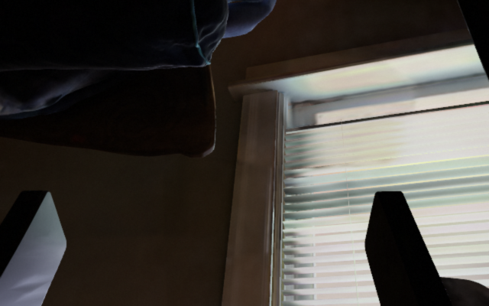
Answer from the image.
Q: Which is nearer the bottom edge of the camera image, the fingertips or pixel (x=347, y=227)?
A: pixel (x=347, y=227)
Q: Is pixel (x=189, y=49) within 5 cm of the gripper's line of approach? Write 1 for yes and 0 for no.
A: 0
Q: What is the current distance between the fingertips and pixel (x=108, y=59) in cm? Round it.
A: 44 cm
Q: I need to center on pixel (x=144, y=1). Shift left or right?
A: left
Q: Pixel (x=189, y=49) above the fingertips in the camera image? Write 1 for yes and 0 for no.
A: 1
